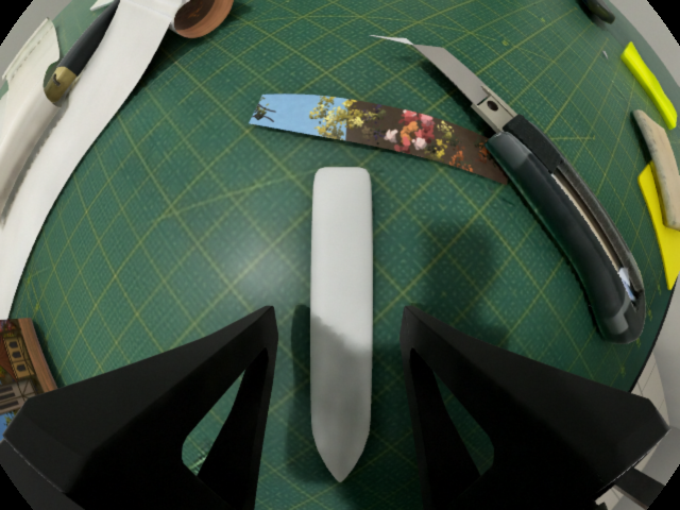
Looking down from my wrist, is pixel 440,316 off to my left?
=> nope
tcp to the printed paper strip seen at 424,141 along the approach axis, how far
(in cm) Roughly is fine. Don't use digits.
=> five centimetres
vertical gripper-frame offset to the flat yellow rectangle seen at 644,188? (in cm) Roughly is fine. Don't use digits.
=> up six centimetres
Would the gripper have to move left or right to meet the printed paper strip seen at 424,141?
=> right
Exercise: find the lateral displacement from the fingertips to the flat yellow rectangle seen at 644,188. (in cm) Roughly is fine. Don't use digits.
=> right twenty-three centimetres
